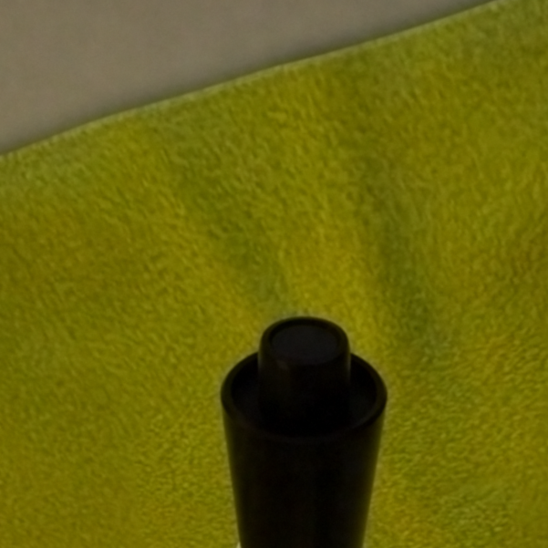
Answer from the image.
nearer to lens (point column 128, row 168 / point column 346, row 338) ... point column 346, row 338
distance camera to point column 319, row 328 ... 145 mm
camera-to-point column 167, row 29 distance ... 302 mm
